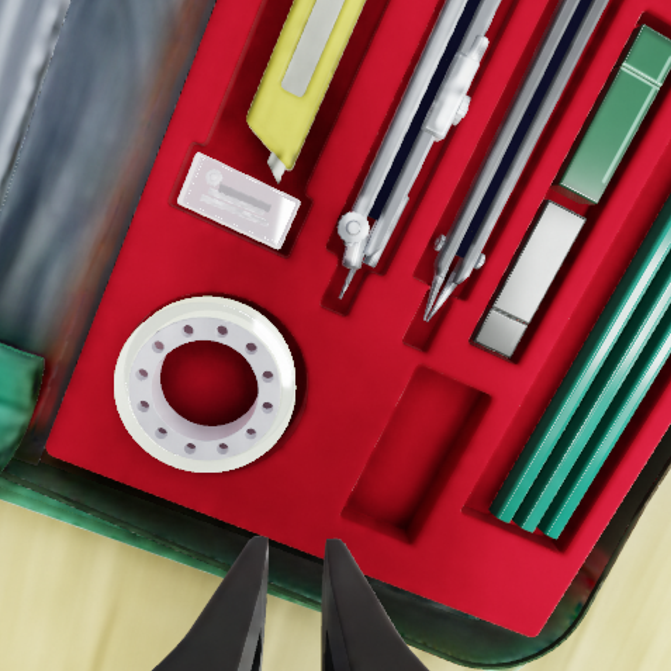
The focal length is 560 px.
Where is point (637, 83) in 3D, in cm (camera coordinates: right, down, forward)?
(6.9, -5.8, 12.9)

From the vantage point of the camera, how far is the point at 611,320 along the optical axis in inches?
5.65

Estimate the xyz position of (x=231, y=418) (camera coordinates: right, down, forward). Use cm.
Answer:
(-2.8, 2.2, 15.0)

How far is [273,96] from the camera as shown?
0.410 feet

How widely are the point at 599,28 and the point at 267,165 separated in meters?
0.084

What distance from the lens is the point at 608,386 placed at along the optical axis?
5.80 inches

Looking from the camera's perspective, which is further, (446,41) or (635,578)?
(635,578)

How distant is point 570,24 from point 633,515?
0.129 meters

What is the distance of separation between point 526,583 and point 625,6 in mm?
148

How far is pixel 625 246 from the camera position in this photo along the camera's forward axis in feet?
0.478

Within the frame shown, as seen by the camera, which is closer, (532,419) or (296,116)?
(296,116)

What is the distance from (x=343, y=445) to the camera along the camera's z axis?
0.477ft

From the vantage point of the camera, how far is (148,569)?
0.167 metres

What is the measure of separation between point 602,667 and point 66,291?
0.207 meters

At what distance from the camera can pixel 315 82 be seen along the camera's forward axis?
0.410 feet

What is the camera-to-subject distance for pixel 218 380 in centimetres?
14.7

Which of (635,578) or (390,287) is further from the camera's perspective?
(635,578)
